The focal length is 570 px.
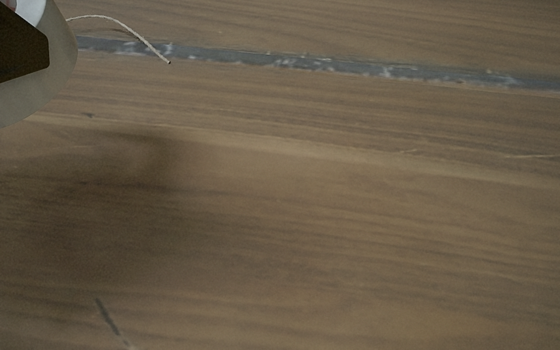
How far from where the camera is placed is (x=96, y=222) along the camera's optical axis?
274 millimetres

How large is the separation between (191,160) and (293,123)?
0.205 feet

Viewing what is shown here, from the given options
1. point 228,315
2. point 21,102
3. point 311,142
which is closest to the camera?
point 21,102

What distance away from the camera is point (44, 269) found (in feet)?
0.84

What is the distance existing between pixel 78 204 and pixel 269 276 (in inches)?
4.13

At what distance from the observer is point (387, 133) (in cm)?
31.6

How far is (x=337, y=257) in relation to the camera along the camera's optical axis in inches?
10.13

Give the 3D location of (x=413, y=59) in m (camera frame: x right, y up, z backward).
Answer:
(0.085, 0.074, -0.365)

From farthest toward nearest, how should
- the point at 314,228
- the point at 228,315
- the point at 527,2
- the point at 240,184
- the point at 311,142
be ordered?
the point at 527,2
the point at 311,142
the point at 240,184
the point at 314,228
the point at 228,315

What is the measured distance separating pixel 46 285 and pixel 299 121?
0.515ft

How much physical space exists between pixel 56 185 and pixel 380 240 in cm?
16.6

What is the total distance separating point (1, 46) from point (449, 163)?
0.21 metres

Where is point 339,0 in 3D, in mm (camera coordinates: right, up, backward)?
(44, 129, -420)

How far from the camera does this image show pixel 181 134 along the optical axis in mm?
318

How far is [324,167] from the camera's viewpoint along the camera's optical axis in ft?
0.98

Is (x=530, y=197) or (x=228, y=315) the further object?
(x=530, y=197)

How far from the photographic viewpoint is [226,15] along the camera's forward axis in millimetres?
407

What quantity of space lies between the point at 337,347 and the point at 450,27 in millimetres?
255

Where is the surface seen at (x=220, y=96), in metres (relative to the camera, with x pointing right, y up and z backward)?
(-0.036, 0.047, -0.341)

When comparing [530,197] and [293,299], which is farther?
[530,197]

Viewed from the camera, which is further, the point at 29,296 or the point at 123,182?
the point at 123,182

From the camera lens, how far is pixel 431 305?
239 mm

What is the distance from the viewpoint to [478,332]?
23.0 cm
